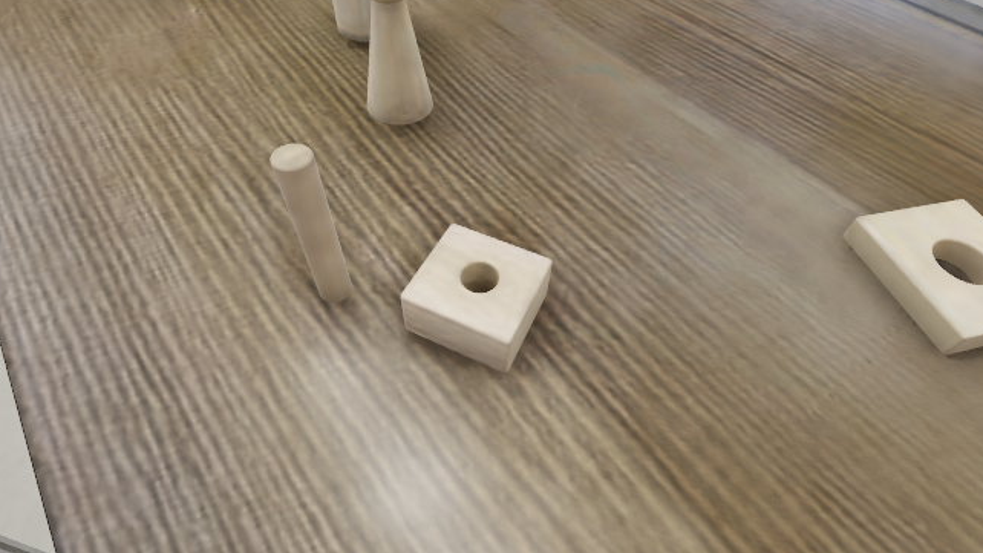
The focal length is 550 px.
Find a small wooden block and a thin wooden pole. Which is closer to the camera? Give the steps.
Small wooden block: at (480, 288), depth ≈ 15.3 cm
Thin wooden pole: at (308, 184), depth ≈ 11.8 cm
Compare the depths: 11.8 < 15.3
Answer: thin wooden pole
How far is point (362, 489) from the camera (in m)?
0.120
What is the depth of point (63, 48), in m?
0.221
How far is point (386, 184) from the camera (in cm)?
18.2
